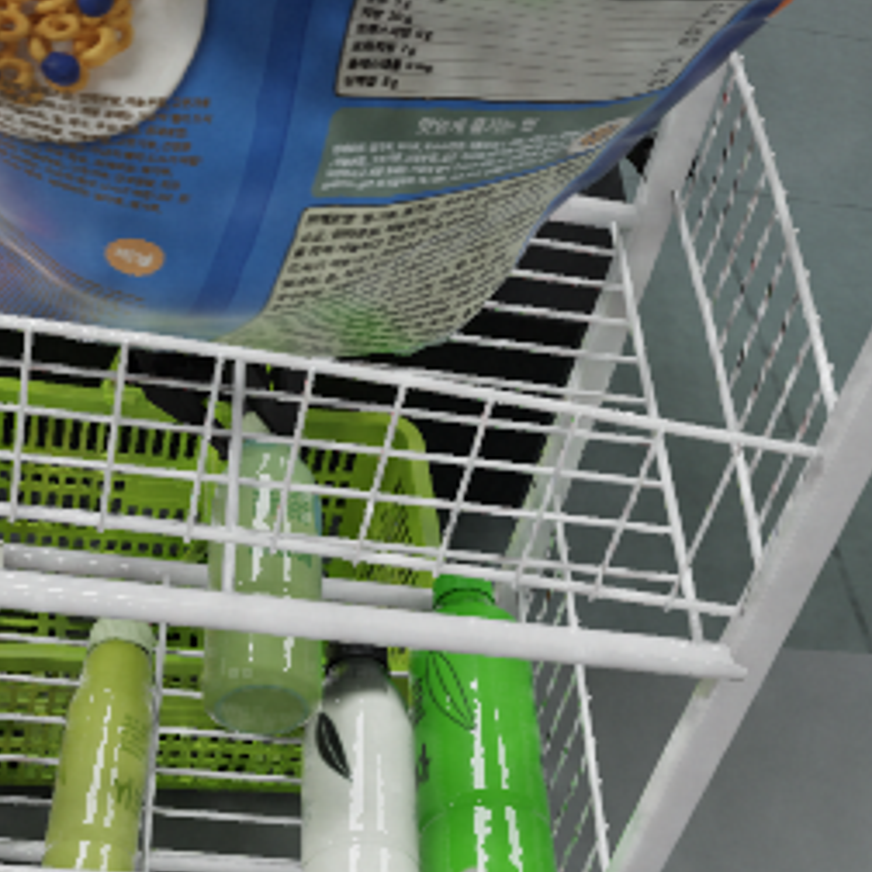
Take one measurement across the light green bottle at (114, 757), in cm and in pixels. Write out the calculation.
True span ≈ 4.0 cm
Endpoints: (59, 751), (147, 762)
Span in pixels = √((147 − 59)² + (762 − 751)²) = 89 px
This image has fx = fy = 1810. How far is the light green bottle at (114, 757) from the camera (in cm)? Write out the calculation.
Depth = focal length × true span ÷ span in pixels = 1810 × 4.0 ÷ 89 = 81.3 cm
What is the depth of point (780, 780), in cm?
142.5
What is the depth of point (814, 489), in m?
0.564
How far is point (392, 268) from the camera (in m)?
0.574
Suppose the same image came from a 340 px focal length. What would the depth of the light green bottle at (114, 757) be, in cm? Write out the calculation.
Depth = focal length × true span ÷ span in pixels = 340 × 4.0 ÷ 89 = 15.3 cm
